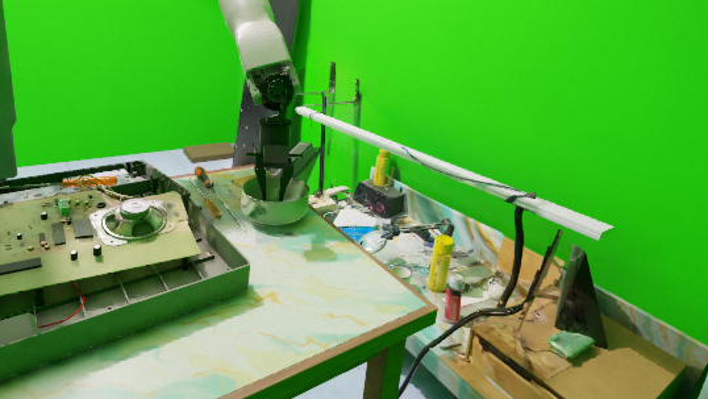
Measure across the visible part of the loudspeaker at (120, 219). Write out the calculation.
True size ≈ 11.7 cm
Edges: (93, 212), (166, 233)
Size in the image = √((166 − 93)² + (233 − 212)²) = 76 px
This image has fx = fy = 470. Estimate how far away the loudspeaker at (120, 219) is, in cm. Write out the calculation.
Distance from the camera = focal length × true size ÷ size in the image = 470 × 11.7 ÷ 76 = 72.4 cm
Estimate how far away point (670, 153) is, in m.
1.295
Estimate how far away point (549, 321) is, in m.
1.381
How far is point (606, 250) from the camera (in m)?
1.465
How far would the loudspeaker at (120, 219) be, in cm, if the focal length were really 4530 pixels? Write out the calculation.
Distance from the camera = focal length × true size ÷ size in the image = 4530 × 11.7 ÷ 76 = 697.4 cm
